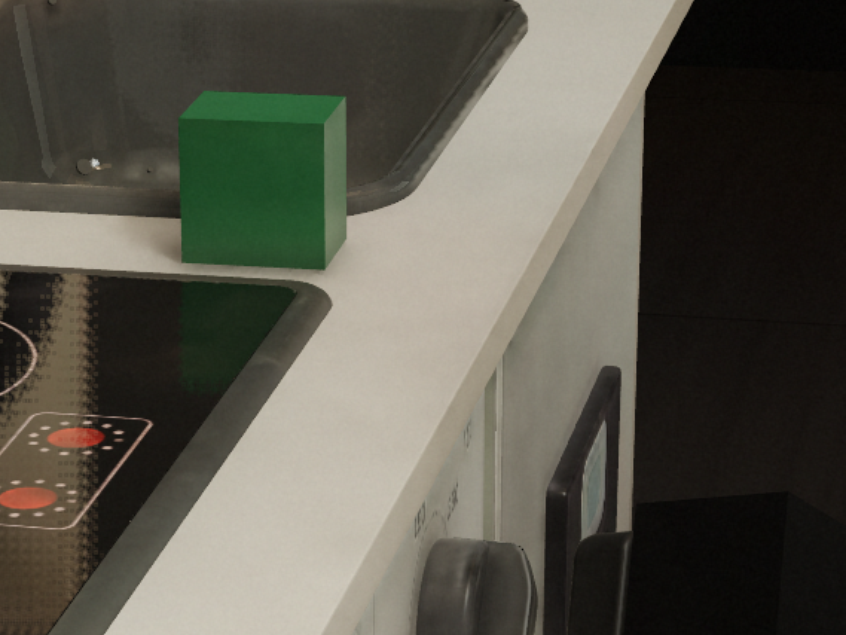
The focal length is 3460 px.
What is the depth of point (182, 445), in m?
0.761
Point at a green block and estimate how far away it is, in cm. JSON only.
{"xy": [244, 185], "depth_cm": 87.7}
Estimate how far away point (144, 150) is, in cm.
115.3
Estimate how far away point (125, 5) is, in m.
1.147
